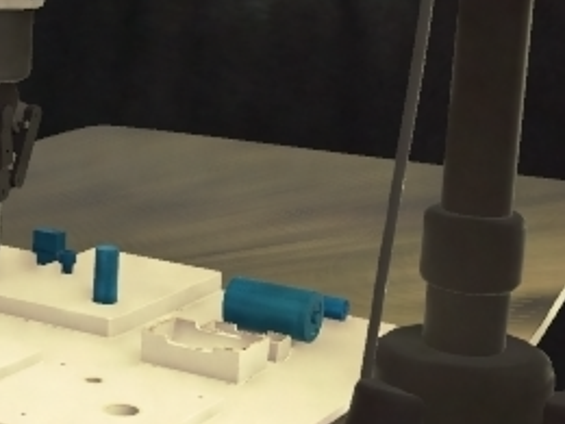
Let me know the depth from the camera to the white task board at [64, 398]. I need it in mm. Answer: Approx. 852 mm.
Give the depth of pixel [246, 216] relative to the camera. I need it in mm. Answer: Approx. 1402 mm.
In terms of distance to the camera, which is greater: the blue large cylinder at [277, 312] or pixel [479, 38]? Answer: The blue large cylinder at [277, 312].
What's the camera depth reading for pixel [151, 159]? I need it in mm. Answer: Approx. 1633 mm.
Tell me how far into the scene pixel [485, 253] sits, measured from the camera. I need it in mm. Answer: Approx. 505 mm.
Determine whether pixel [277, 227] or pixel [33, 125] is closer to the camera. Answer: Pixel [33, 125].
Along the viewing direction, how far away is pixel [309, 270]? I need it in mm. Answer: Approx. 1229 mm.
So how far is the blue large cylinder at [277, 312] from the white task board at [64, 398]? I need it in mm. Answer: Approx. 198 mm.
